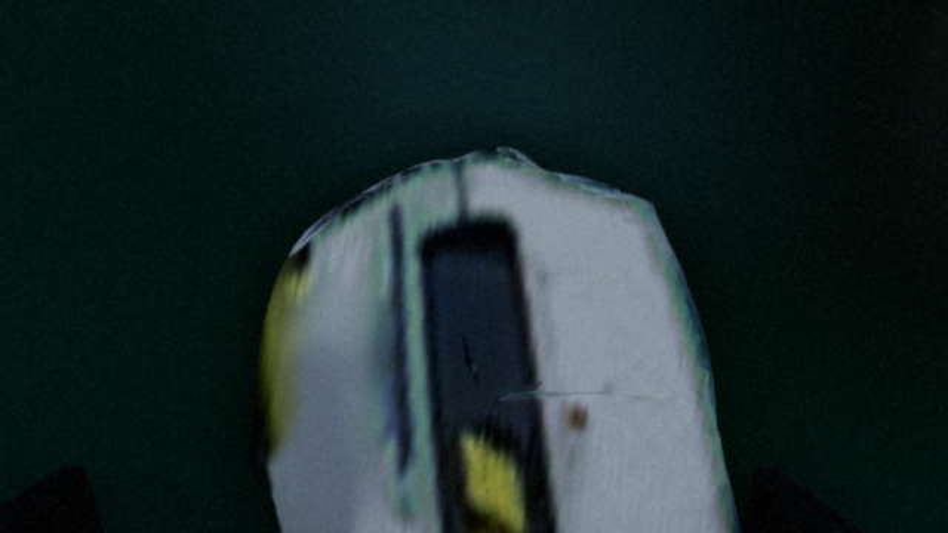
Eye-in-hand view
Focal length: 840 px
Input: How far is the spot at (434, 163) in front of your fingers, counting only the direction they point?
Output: 3.1 centimeters
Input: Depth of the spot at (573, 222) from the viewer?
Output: 12.4 centimeters
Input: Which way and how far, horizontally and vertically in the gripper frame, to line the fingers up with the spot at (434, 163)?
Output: 0.2 centimeters right; 3.9 centimeters up
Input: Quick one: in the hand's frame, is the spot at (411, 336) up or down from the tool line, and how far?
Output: 2.4 centimeters up
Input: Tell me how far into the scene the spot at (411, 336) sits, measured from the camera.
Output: 11.4 centimeters
